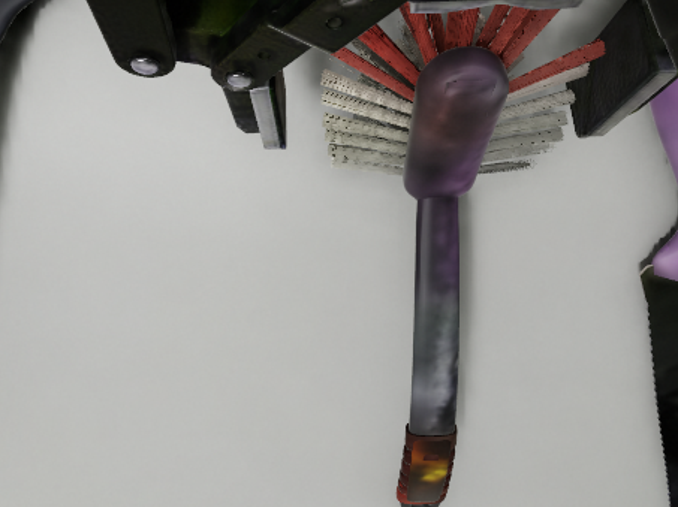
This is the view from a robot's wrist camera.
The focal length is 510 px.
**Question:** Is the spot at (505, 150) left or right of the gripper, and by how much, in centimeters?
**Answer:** right 2.9 cm

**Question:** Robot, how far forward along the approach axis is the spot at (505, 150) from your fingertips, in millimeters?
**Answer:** 7 mm

